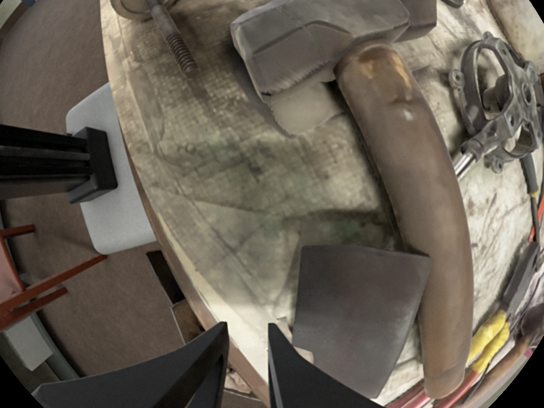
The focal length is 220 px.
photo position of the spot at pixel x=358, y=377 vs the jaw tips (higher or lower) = Lower.
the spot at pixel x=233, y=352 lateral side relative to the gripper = Left.
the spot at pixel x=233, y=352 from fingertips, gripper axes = Left by 0.5 inches, down by 1.6 inches, forward by 1.0 inches.
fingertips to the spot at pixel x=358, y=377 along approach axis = 0.2 inches.
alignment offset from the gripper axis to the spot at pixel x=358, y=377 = Right by 2.4 inches, down by 2.0 inches.
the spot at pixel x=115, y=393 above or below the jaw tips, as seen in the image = Below.
